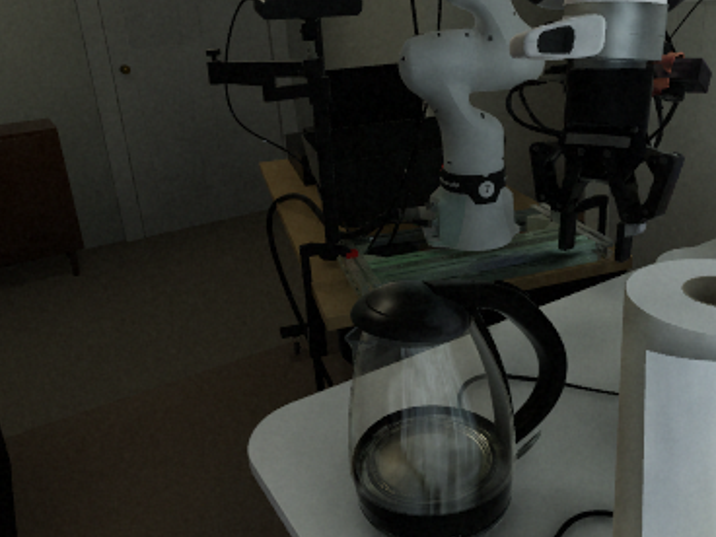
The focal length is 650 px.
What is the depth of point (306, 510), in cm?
62.5
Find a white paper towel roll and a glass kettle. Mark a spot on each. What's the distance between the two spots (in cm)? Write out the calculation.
White paper towel roll: at (699, 479), depth ≈ 35.8 cm
Glass kettle: at (444, 376), depth ≈ 52.3 cm
Offset in the image plane ≈ 12.7 cm
Depth offset = 52.3 − 35.8 = 16.5 cm
Straight-line distance = √(offset in the image plane² + depth offset²) = √(12.7² + 16.5²) = 20.8 cm
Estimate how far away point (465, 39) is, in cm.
109.5
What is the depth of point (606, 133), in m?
0.58
